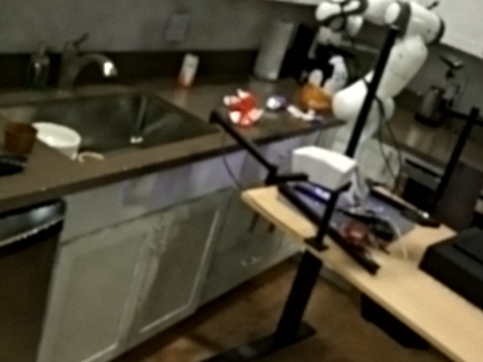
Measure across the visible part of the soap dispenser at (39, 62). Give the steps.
True span ≈ 16.5 cm
Edge pixels: (33, 89), (45, 42)
Span in the image = √((45 - 33)² + (89 - 42)²) = 49 px
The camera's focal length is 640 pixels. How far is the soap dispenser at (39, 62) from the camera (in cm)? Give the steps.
Distance from the camera = focal length · true span / span in the image = 640 · 16.5 / 49 = 215.5 cm
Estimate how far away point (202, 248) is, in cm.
249.6
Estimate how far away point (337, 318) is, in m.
3.188
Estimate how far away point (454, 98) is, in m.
3.537
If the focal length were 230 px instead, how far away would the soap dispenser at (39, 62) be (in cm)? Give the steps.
Distance from the camera = focal length · true span / span in the image = 230 · 16.5 / 49 = 77.4 cm
